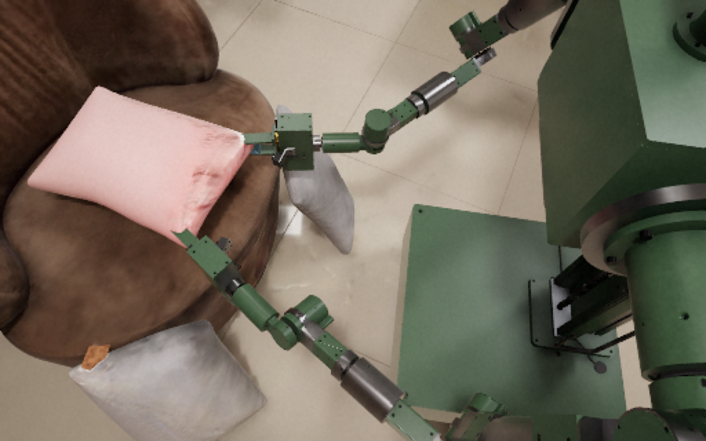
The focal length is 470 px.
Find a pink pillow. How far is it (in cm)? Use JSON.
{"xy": [182, 182], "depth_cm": 89.8}
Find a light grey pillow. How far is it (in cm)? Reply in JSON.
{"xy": [193, 374], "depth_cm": 95.9}
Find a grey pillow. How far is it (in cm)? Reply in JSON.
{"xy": [327, 189], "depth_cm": 123.6}
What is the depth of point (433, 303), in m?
1.141
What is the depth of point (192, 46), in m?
1.148
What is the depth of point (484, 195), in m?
1.584
